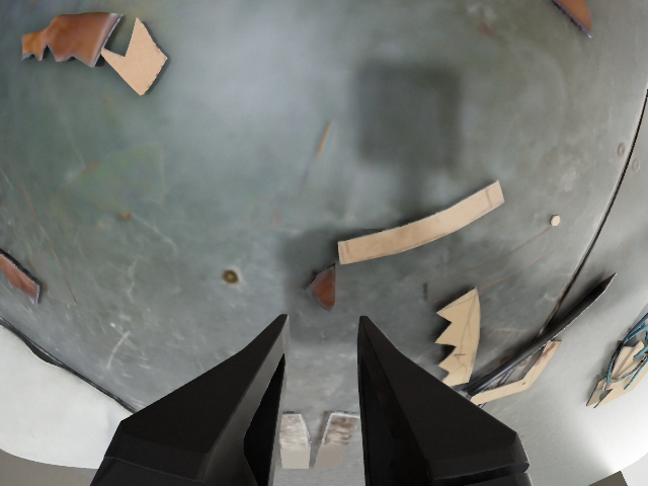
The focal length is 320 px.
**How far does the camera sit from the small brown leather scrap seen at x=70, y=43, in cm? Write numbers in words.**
Ten centimetres.

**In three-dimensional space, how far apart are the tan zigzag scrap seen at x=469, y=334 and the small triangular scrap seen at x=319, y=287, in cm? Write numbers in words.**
Ten centimetres.

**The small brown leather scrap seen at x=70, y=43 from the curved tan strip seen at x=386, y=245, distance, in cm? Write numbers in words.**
Nineteen centimetres.

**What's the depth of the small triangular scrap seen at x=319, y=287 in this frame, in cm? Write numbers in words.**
Sixteen centimetres.

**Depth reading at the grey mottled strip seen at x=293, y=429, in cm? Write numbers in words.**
Twenty-two centimetres.

